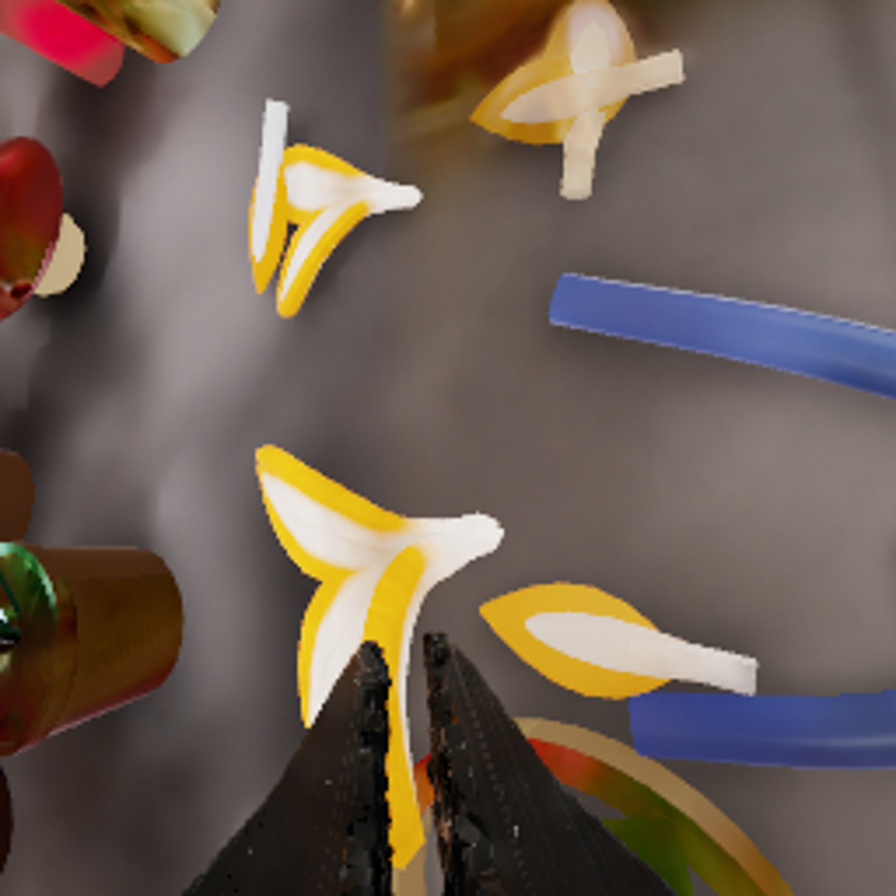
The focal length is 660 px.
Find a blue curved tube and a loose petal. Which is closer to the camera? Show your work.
Blue curved tube: at (876, 733), depth ≈ 11.0 cm
Loose petal: at (271, 190), depth ≈ 19.2 cm
Compare the depths: 11.0 < 19.2
Answer: blue curved tube
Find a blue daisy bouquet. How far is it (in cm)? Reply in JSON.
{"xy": [19, 635], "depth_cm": 17.6}
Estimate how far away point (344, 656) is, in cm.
10.6
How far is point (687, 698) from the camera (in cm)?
12.7
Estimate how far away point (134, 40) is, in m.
0.237
